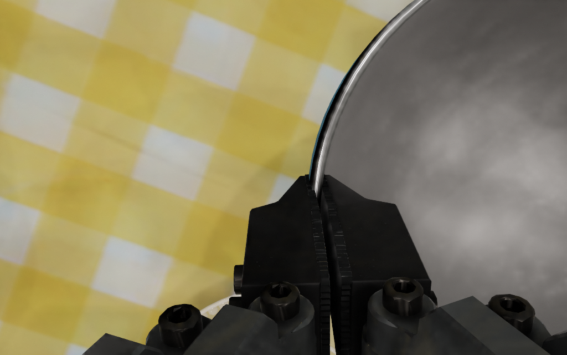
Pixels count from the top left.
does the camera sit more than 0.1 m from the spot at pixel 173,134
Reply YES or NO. YES
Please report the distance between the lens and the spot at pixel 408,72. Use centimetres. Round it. approx. 15 cm
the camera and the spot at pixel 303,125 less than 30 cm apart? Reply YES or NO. YES
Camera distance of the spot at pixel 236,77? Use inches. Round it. approx. 9 in
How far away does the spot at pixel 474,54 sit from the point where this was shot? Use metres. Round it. approx. 0.16 m
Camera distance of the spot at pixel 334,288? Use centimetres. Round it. approx. 9 cm
